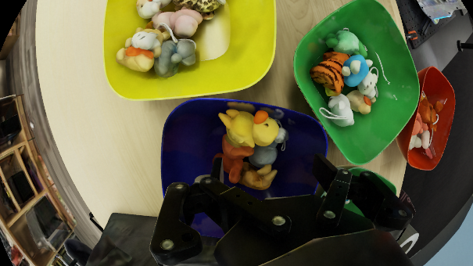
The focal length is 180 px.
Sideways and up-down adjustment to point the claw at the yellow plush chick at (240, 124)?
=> The move is 2.5 cm to the left and 2.3 cm up.
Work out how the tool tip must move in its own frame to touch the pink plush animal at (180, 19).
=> To get to the pink plush animal at (180, 19): 9.9 cm to the left, 15.8 cm up and 6.3 cm forward.
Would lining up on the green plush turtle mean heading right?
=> Yes
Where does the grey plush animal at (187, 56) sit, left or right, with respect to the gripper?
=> Left!
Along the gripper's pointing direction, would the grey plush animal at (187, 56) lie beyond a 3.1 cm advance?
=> Yes
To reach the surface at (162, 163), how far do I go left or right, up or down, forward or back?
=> 11.7 cm to the left, 1.3 cm down and 2.0 cm forward from the fingertips.
